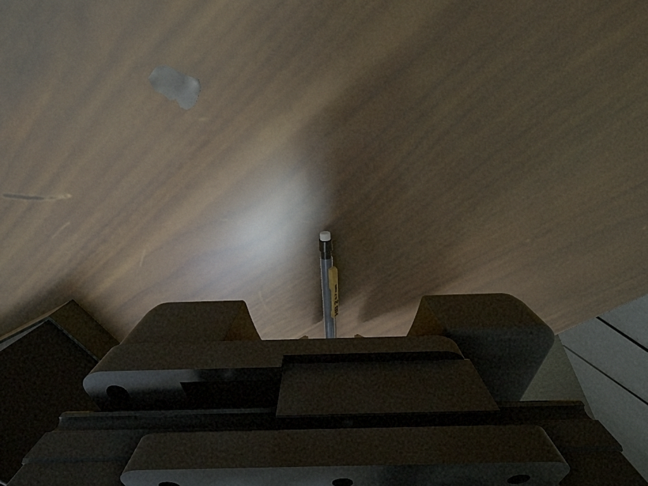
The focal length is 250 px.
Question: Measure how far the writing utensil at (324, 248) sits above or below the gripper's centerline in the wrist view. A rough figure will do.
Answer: 6 cm up

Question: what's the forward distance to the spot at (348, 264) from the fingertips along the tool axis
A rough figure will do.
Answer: Approximately 2 cm

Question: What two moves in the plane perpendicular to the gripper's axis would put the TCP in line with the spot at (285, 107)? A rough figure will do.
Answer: 2 cm to the left / 13 cm up

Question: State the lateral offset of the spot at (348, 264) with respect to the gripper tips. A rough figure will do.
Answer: 1 cm to the right

